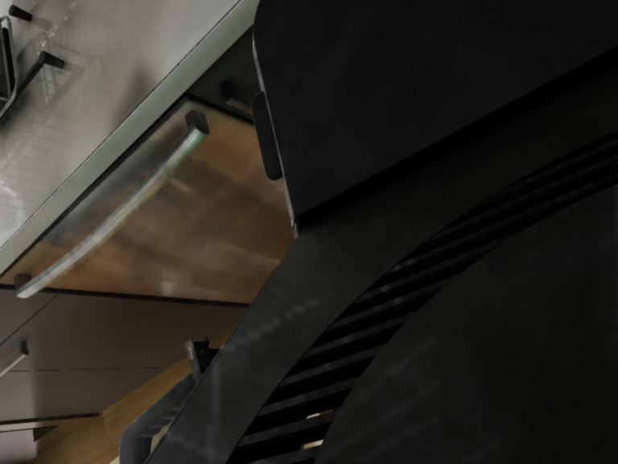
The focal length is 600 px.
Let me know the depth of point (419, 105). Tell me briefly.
Depth: 14.5cm.
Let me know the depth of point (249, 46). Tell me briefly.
Depth: 81.4cm.
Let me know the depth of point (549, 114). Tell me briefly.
Depth: 12.0cm.
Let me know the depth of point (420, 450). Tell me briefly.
Depth: 6.2cm.
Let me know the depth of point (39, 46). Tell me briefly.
Depth: 105.5cm.
